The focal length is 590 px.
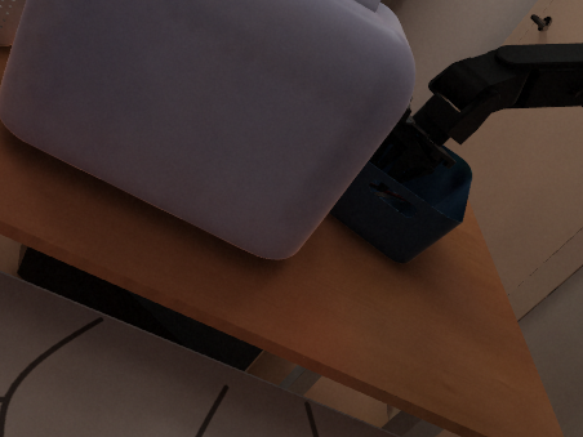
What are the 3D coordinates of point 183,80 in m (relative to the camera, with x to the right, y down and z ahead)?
(-0.097, -0.125, 0.518)

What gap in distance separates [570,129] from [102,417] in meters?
1.43

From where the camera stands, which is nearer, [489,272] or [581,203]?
[489,272]

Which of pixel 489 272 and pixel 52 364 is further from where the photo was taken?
pixel 489 272

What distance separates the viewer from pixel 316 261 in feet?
2.37

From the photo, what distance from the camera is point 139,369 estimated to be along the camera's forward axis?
0.59 meters

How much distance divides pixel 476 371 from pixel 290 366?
0.99 meters

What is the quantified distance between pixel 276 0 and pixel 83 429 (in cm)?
41.0

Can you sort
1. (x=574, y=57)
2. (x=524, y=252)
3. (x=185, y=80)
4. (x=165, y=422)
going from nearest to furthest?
(x=185, y=80), (x=165, y=422), (x=574, y=57), (x=524, y=252)

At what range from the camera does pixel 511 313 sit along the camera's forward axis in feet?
2.92

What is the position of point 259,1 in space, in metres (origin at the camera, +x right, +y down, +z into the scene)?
(-0.027, -0.183, 0.486)

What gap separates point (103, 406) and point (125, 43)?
33.2 cm

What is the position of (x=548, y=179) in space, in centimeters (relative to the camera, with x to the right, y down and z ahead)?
(66.1, -10.2, 156.4)

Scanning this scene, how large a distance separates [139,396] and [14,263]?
3.276 ft

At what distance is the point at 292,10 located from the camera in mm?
493

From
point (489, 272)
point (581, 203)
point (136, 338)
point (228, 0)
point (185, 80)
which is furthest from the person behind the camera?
point (581, 203)

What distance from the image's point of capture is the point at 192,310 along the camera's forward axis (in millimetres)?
563

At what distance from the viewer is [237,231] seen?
24.09 inches

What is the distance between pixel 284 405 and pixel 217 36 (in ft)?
1.32

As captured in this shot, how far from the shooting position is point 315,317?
0.65 m

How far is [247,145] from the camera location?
1.812ft

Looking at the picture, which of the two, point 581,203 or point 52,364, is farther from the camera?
point 581,203

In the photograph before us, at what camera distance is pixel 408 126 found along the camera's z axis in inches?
31.45
